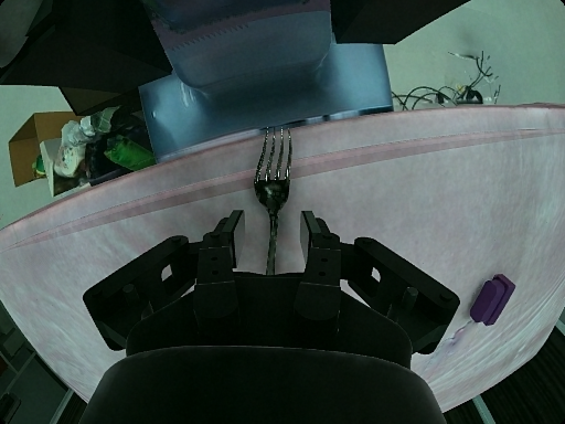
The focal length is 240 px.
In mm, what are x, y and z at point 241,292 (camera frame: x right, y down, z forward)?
(-14, 26, 75)

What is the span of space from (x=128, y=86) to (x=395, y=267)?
58.2 centimetres

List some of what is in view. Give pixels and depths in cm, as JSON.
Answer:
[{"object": "purple block", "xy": [486, 310], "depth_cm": 20.1}, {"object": "fork", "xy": [274, 195], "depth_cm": 16.4}]

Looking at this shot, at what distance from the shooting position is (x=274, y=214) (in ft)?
0.579

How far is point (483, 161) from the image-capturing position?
17.0 centimetres

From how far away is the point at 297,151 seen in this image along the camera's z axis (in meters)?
0.179

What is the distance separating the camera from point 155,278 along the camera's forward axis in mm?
86

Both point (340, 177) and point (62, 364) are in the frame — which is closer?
point (340, 177)

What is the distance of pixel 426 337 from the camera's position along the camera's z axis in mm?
62

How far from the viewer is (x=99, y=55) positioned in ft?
0.730

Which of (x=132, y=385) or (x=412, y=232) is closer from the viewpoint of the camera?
(x=132, y=385)

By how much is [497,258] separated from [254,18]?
1.454 ft

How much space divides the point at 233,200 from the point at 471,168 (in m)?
0.215

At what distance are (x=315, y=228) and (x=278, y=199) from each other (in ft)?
0.158

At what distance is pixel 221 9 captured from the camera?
0.219 meters

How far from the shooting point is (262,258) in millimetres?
198

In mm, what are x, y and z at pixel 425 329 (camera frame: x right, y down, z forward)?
(47, 39, 63)

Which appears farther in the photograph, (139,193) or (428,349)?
(139,193)
